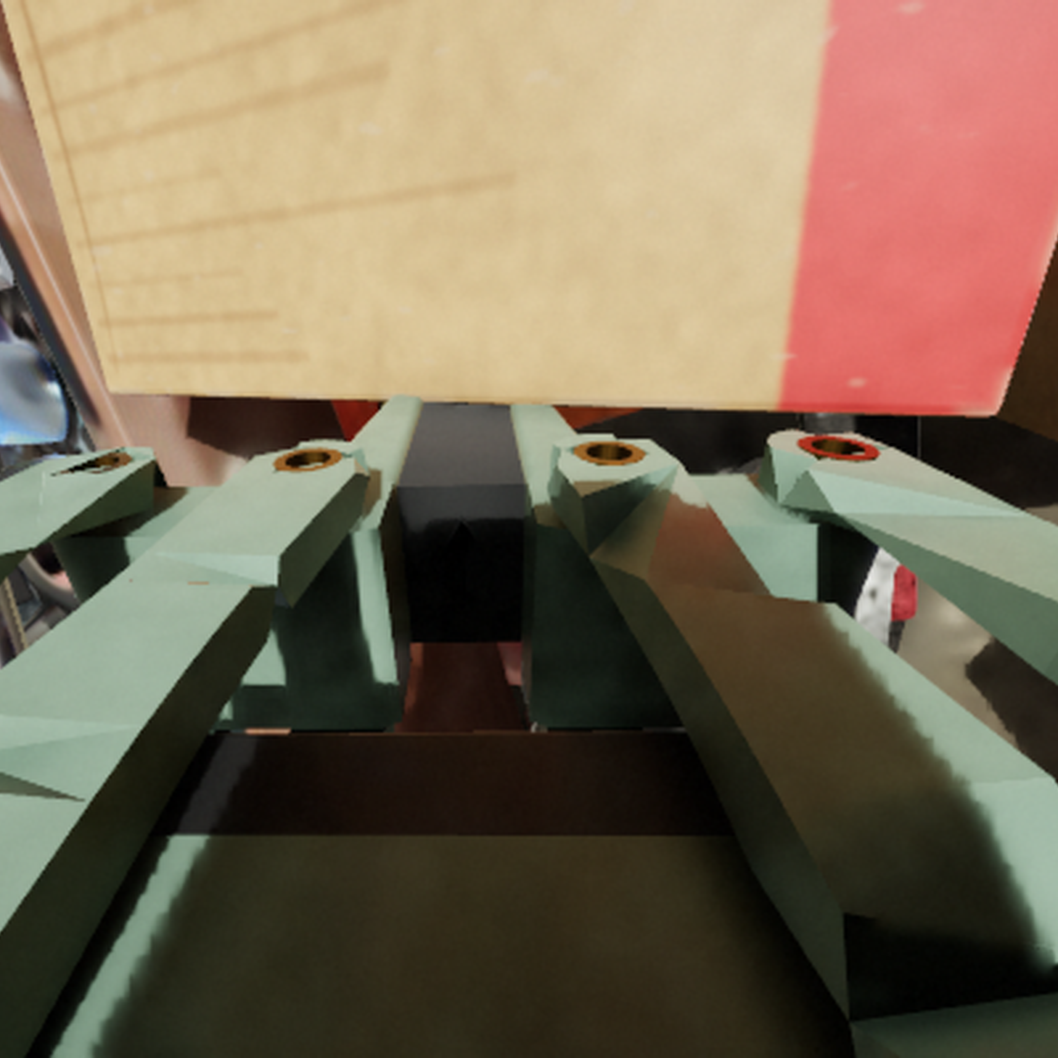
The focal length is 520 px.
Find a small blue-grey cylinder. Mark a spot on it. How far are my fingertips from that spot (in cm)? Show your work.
Where the fingertips would meet: pixel (468, 435), depth ≈ 10.2 cm
Small blue-grey cylinder: pixel (17, 376), depth ≈ 19.4 cm
Forward = object depth - fingertip depth = 19.4 - 10.2 = 9.2 cm
Right of the fingertips ≈ -16.6 cm
Down from the fingertips ≈ -3.9 cm
Total distance = √(forward² + right² + down²) = √(9.2² + (-16.6)² + (-3.9)²) = 19.4 cm
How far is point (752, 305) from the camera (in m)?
0.06
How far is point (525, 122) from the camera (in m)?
0.07
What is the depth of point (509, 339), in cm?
7.6
